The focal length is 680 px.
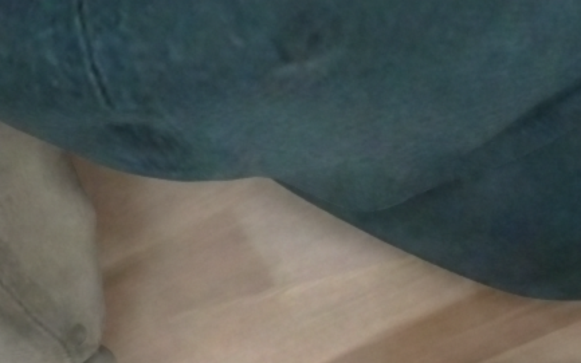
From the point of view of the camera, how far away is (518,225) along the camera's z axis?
186 millimetres

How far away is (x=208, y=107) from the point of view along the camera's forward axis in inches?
4.55

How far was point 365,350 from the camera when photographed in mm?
232

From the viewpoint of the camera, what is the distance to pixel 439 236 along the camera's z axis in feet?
0.639

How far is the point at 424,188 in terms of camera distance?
0.171 m

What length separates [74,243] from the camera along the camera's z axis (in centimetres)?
16.1

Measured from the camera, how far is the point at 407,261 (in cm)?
22.3

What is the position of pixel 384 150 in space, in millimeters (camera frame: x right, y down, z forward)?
(19, -6, 142)

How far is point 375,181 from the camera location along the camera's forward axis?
0.529 ft

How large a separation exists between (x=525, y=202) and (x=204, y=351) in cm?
11.5

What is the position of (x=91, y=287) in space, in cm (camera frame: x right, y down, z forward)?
(-5.1, 2.7, 16.8)

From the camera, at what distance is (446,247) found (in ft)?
0.655

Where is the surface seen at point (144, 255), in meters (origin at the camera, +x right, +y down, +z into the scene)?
(-0.048, 0.024, 0.215)
